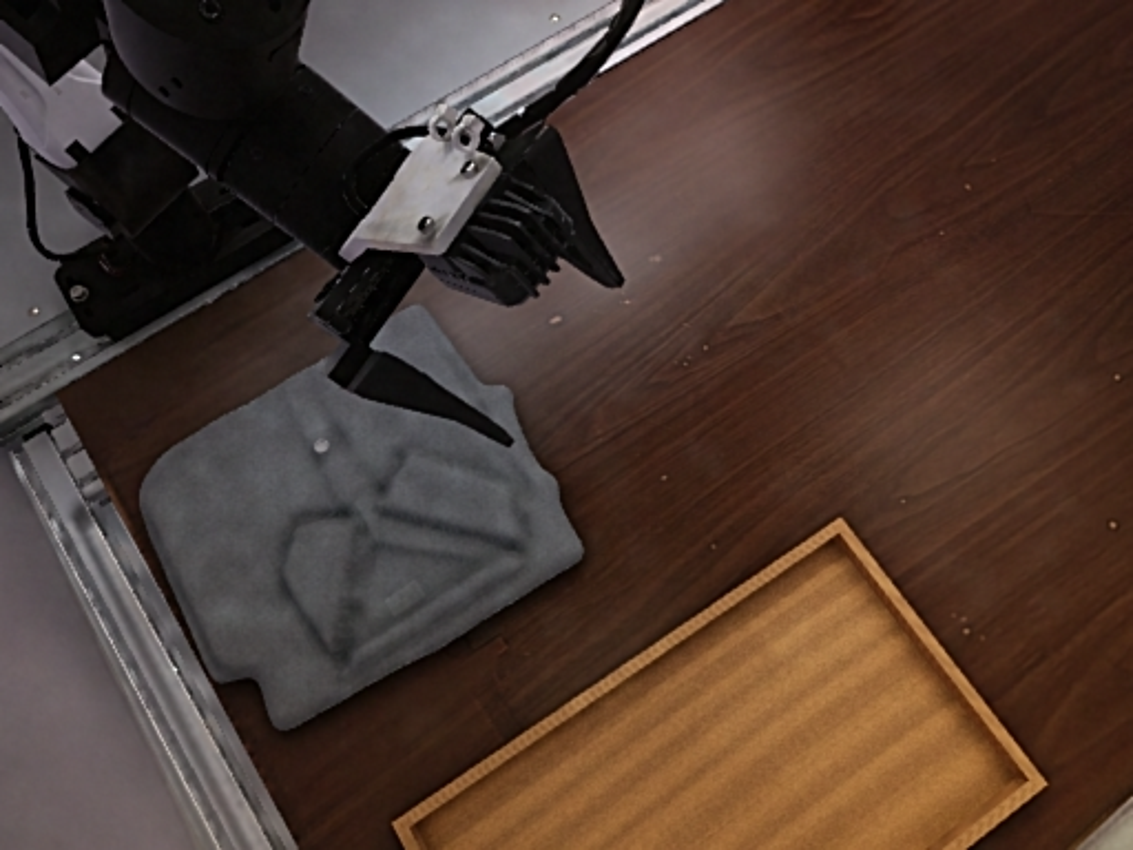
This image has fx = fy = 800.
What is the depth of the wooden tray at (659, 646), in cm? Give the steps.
True span ≈ 36.4 cm
Edge pixels: (396, 827), (839, 524)
Span in the image = √((839 − 396)² + (827 − 524)²) = 537 px
Depth = focal length × true span / span in the image = 800 × 36.4 / 537 = 54.2 cm
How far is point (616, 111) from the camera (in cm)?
73.1
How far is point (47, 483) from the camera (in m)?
0.661
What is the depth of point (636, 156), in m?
0.714
